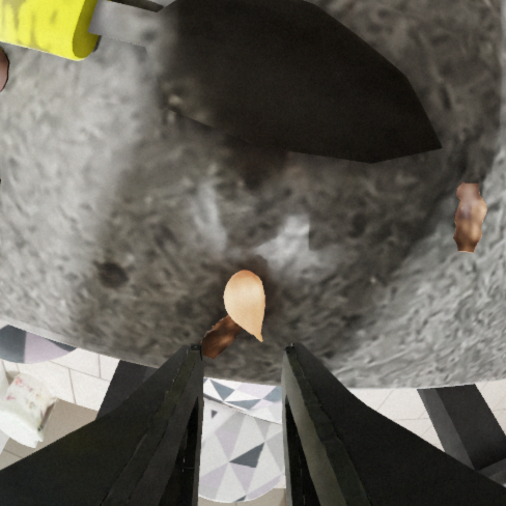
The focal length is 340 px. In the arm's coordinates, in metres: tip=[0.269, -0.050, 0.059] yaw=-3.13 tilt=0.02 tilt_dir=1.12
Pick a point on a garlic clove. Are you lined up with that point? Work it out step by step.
Garlic clove: at (241, 297)
Going straight down, the gripper lands at: (243, 302)
Offset right in the image ~ -0.001 m
Offset up in the image ~ 0.002 m
Image right, in the arm's axes = (cos(yaw), sin(yaw)) = (cos(-3.13), sin(-3.13)) = (-1.000, -0.012)
Image up, in the arm's axes = (-sin(yaw), cos(yaw)) = (0.012, -1.000)
Move = offset right * image right + offset up * image up = -0.001 * (-1.000, -0.012) + 0.002 * (0.012, -1.000) = (0.001, -0.002) m
New position = tip + move = (0.269, -0.050) + (0.001, -0.002) = (0.270, -0.052) m
Distance to move = sqrt(0.001**2 + (-0.002)**2) = 0.002 m
Lined up (within 0.02 m)? 0.002 < 0.02, so yes
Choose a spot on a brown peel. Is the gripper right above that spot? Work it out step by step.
Brown peel: at (467, 197)
Going straight down, the gripper lands at: (243, 302)
Offset right in the image ~ 0.082 m
Offset up in the image ~ 0.035 m
Image right, in the arm's axes = (cos(yaw), sin(yaw)) = (cos(-3.13), sin(-3.13)) = (-1.000, -0.012)
Image up, in the arm's axes = (-sin(yaw), cos(yaw)) = (0.012, -1.000)
Move = offset right * image right + offset up * image up = 0.082 * (-1.000, -0.012) + 0.035 * (0.012, -1.000) = (-0.082, -0.036) m
New position = tip + move = (0.269, -0.050) + (-0.082, -0.036) = (0.187, -0.086) m
Distance to move = sqrt((-0.082)**2 + (-0.036)**2) = 0.090 m
Lined up (within 0.02 m)? 0.090 >= 0.02, so no
